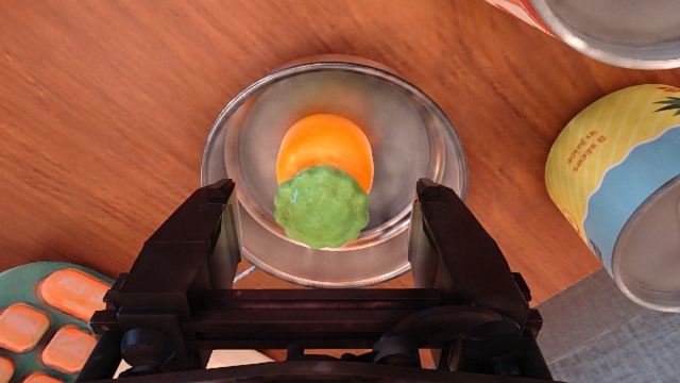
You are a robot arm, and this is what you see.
Q1. How far does point x=612, y=135 sit to either side of the jaws?
a) 4 in right
b) 4 in left
A1. a)

Q2. How far does point x=136, y=153 sit to either side of the jaws?
a) 3 in left
b) 3 in right
A2. a)

Q3. How far does the arm still need to advance before the fingertips are even with point x=156, y=62?
a) 9 in
b) 20 in
c) 2 in
d) 4 in
A3. c)

